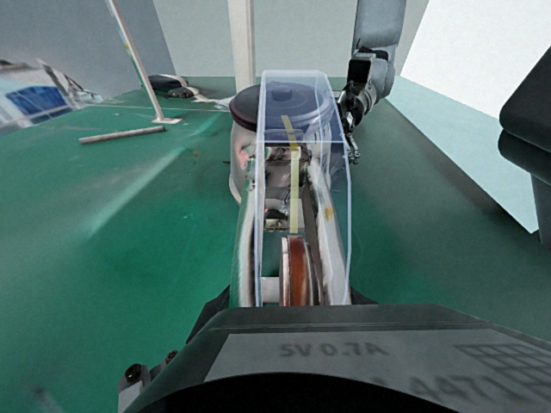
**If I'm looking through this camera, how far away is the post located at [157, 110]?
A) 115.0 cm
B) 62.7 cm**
B

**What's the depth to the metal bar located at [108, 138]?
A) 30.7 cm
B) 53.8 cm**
B

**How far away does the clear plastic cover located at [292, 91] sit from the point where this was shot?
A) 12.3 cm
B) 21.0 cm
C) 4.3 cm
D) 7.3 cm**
A

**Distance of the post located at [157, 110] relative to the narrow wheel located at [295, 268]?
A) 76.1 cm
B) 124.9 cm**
A

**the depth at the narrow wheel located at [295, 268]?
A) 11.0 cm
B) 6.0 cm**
A

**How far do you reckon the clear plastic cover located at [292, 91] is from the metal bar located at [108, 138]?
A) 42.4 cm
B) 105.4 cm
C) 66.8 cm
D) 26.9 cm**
C

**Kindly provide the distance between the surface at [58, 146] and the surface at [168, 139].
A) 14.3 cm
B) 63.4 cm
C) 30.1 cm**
C

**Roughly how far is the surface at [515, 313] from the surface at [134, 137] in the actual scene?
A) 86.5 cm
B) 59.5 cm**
A

